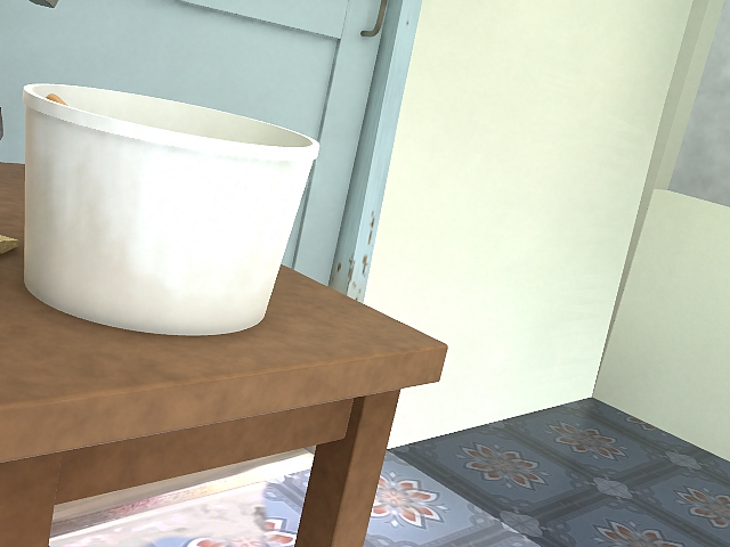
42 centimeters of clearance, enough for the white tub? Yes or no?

yes

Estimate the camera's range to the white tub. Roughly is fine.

about 53 centimeters

